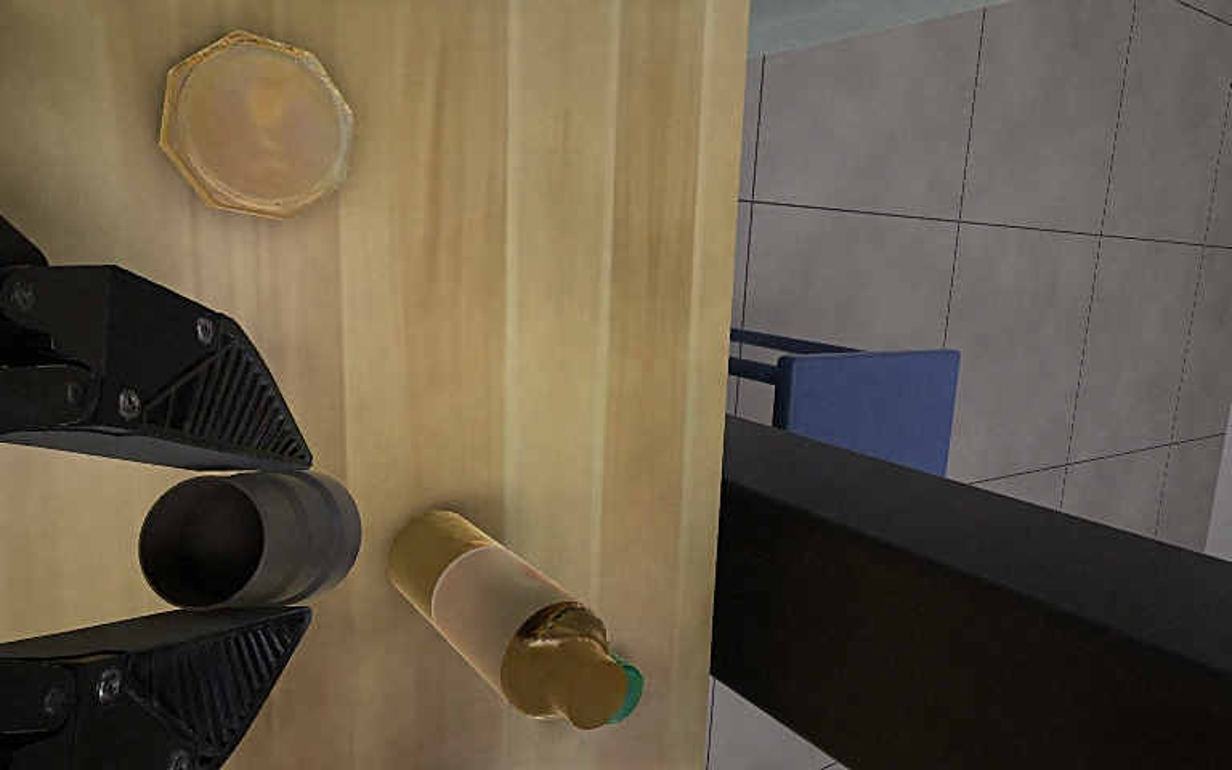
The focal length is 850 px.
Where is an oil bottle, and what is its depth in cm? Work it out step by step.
Position in the image: (517, 605)
Endpoints: (468, 660), (550, 579)
Apparent size = √((550 − 468)² + (660 − 579)²) = 115 px
Actual size ≈ 4.3 cm
Depth = focal length × actual size ÷ apparent size = 850 × 4.3 ÷ 115 = 31.8 cm
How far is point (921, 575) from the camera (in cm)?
45.6
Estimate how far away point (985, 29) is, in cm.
174.5
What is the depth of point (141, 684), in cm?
13.0
